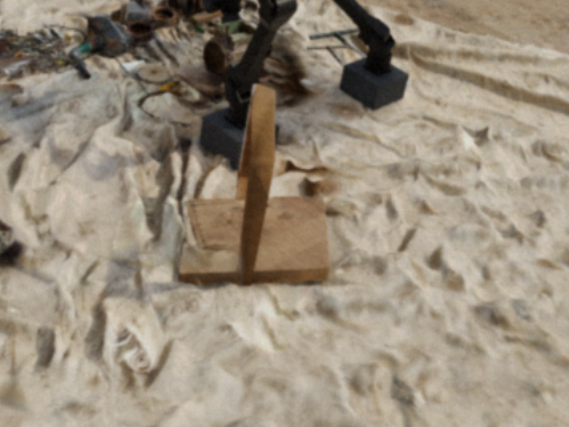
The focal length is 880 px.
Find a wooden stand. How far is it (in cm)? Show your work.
Pixel: (225, 253)
Edge pixels: (253, 85), (253, 284)
Size in pixels = 284 - 85 = 199 px
Actual size ≈ 42.7 cm
Distance = focal length * actual size / size in pixels = 880 * 42.7 / 199 = 188.8 cm
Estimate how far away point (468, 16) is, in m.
3.298
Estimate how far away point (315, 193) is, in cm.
221.4
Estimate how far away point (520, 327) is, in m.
1.925
